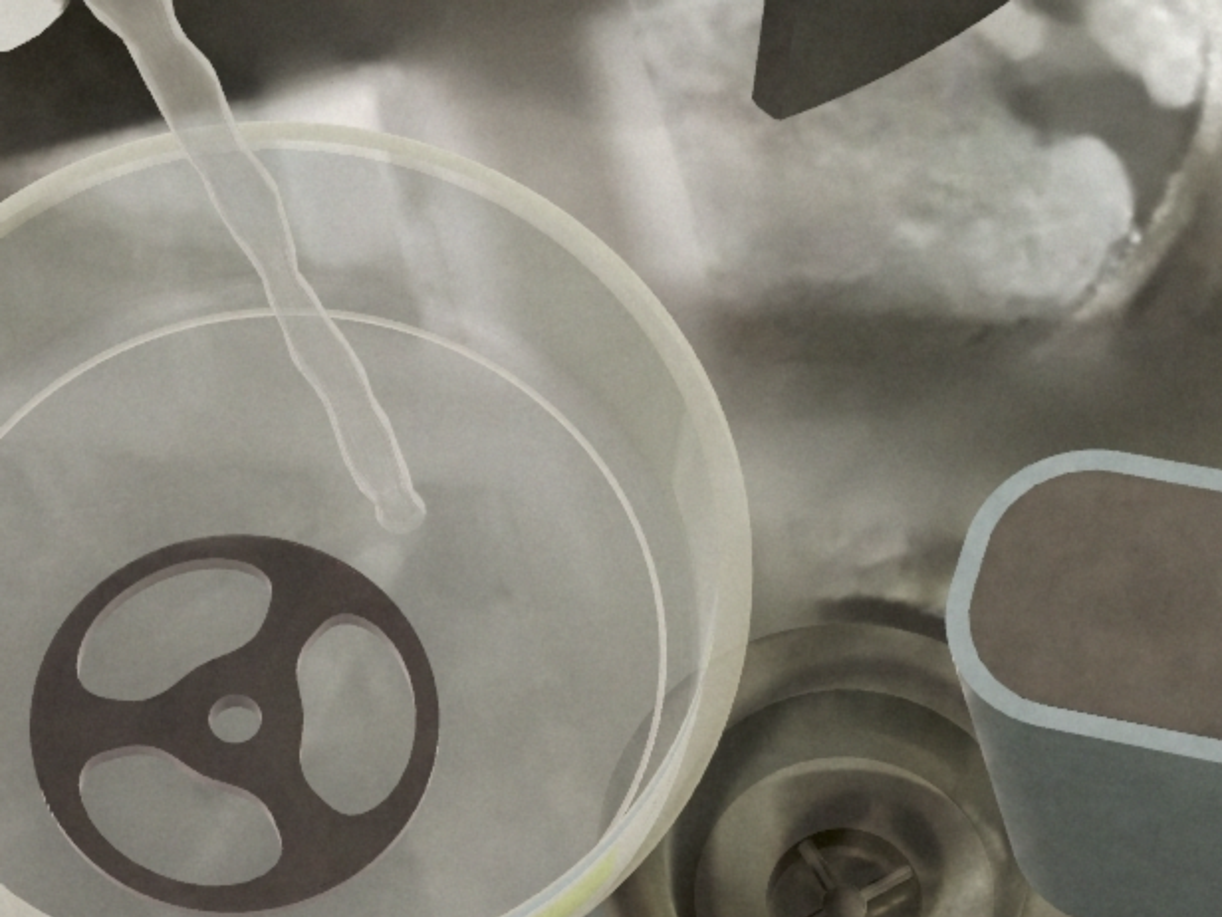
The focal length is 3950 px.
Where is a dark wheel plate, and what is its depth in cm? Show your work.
Position in the image: (94, 721)
Opposite edges: (30, 726), (438, 726)
Size in the image = 438 - 30 = 408 px
Physical size ≈ 9.8 cm
Depth = focal length × physical size / size in the image = 3950 × 9.8 / 408 = 94.9 cm
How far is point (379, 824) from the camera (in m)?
0.947
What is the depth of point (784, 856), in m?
1.003
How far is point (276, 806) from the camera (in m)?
0.947
